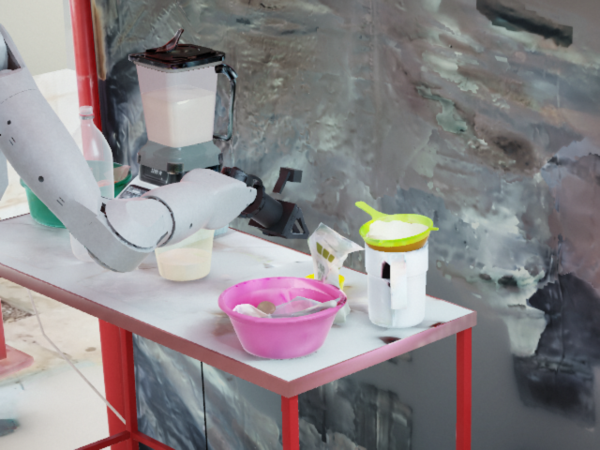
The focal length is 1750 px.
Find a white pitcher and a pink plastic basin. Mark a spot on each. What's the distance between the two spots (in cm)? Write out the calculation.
White pitcher: pixel (402, 304), depth ≈ 335.0 cm
Pink plastic basin: pixel (311, 330), depth ≈ 324.6 cm
Offset in the image plane ≈ 18.0 cm
Depth offset = 335.0 - 324.6 = 10.4 cm
Distance = √(offset in the image plane² + depth offset²) = √(18.0² + 10.4²) = 20.8 cm
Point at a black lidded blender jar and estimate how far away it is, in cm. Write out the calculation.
Location: (187, 120)
Edges: (185, 68), (185, 171)
Span in the image = 171 - 68 = 103 px
Real span ≈ 22.9 cm
Distance = focal length × real span / span in the image = 1750 × 22.9 / 103 = 389.1 cm
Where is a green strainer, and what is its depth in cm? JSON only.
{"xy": [392, 237], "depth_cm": 345.3}
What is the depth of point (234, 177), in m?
3.350
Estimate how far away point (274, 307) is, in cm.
338.2
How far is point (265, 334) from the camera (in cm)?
323.5
